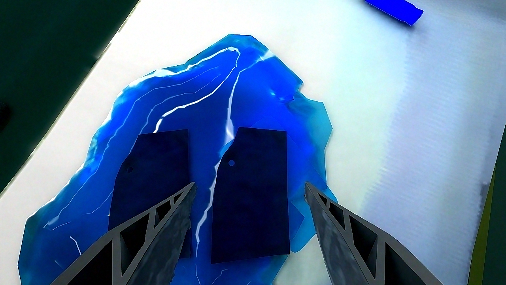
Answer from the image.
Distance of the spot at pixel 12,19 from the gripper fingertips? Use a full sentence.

Distance from the claw tips to the spot at pixel 12,19 is estimated at 297 mm.

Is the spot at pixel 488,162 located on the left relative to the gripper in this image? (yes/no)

no

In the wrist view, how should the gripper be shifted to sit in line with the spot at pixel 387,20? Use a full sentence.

Aligning the claw with the spot at pixel 387,20 in the tool frame takes 118 mm to the right and 90 mm up.

